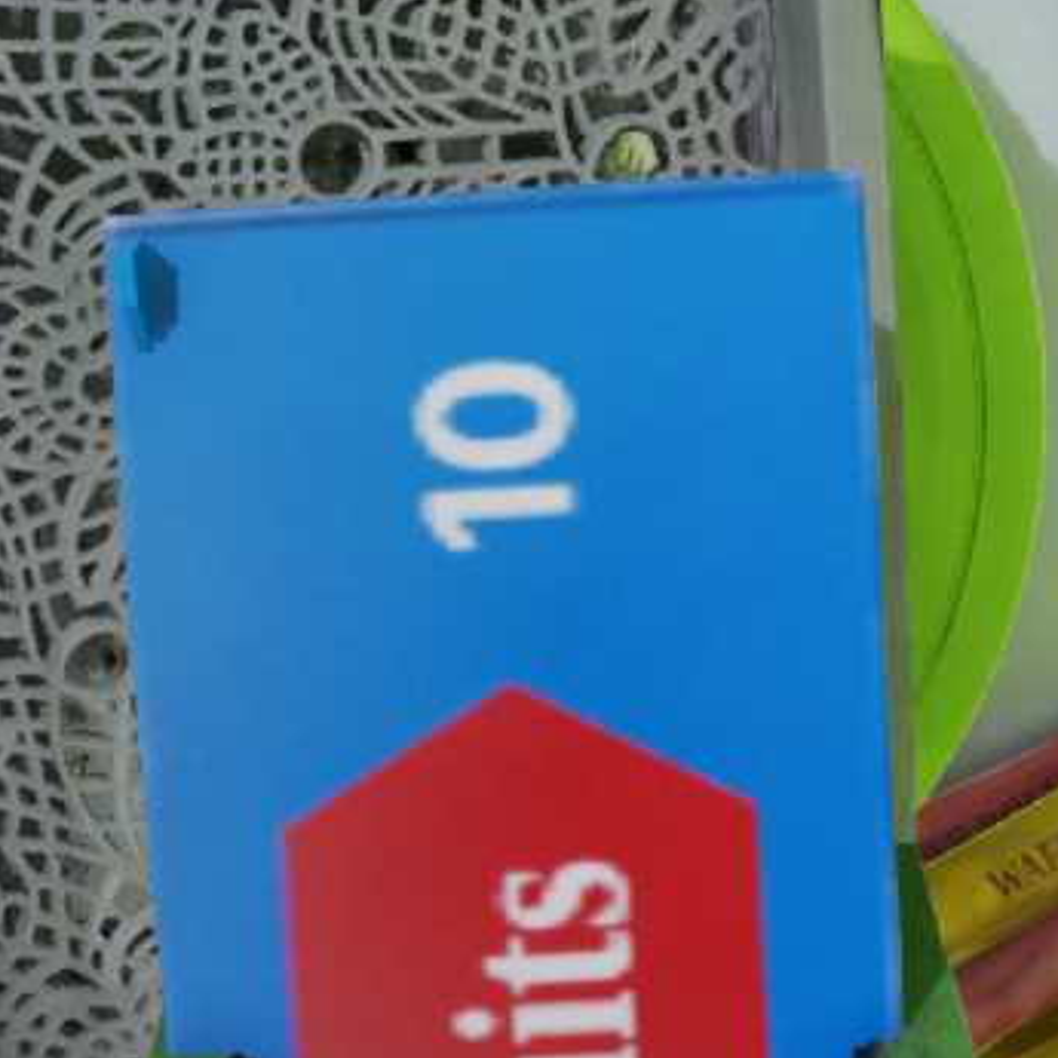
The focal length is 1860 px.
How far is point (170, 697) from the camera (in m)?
0.126
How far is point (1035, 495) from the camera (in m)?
0.429
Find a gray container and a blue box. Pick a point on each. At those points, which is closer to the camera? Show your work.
Gray container: pixel (832, 102), depth ≈ 31.1 cm
Blue box: pixel (642, 418), depth ≈ 12.4 cm
Compare the depths: 12.4 < 31.1
Answer: blue box
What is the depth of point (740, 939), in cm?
12.7
